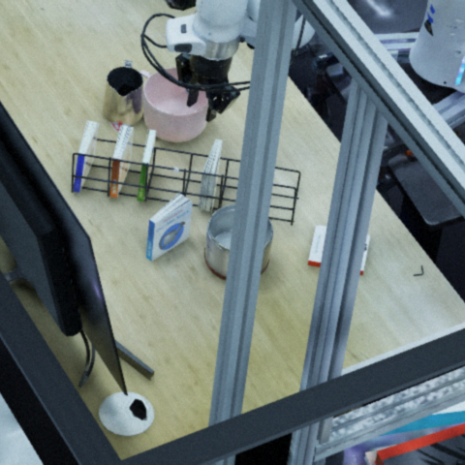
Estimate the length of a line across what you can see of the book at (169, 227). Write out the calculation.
Actual size ≈ 10.6 cm
Endpoints: (146, 248), (191, 208)
Size in the image = √((191 - 146)² + (248 - 208)²) = 60 px
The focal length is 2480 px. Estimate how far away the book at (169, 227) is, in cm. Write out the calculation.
Distance = focal length × actual size / size in the image = 2480 × 10.6 / 60 = 438.1 cm
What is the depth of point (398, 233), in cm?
447.8
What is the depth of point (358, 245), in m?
3.280
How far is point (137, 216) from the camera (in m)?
4.438
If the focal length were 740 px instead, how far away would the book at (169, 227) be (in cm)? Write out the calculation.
Distance = focal length × actual size / size in the image = 740 × 10.6 / 60 = 130.7 cm
